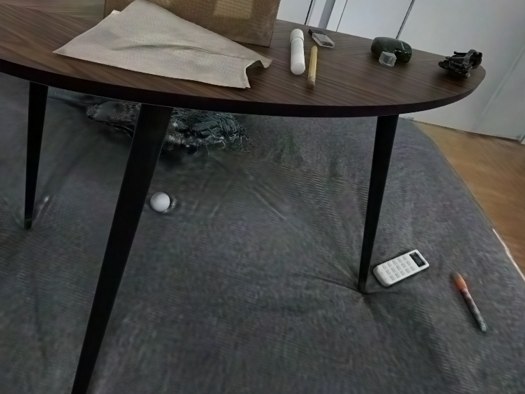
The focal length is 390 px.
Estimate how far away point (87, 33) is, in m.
0.366
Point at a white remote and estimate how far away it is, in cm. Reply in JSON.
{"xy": [395, 266], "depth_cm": 85.0}
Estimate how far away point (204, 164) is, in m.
1.017
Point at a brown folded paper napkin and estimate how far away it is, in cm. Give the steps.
Pixel: (189, 45)
Opposite edges: (95, 25), (269, 64)
Size in pixels = √((269 - 95)² + (64 - 25)²) = 178 px
Real size ≈ 17.6 cm
Depth = focal length · real size / size in pixels = 390 · 17.6 / 178 = 38.6 cm
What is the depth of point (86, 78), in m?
0.300
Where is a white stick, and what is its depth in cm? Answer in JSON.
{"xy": [298, 39], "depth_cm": 46.6}
